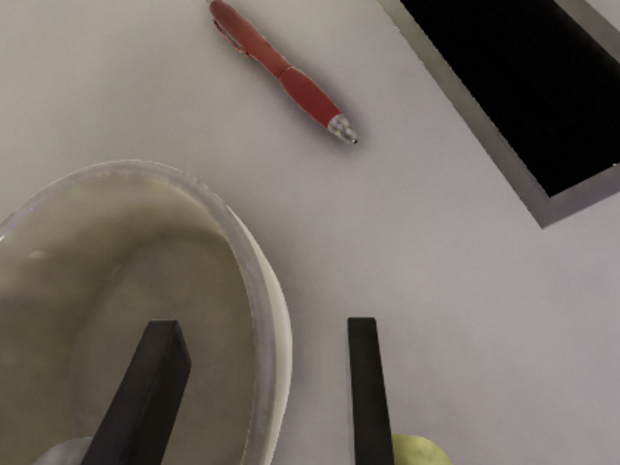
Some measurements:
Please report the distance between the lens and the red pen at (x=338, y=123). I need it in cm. Estimated at 16 cm.
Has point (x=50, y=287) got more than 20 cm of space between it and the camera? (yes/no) No.
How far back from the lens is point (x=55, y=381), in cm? Roughly 17 cm.
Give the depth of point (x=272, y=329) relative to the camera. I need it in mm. That's 101 mm.
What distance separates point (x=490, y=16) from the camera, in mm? The camera is 198 mm from point (x=490, y=16).
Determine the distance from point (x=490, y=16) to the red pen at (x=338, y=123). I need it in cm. ~13 cm
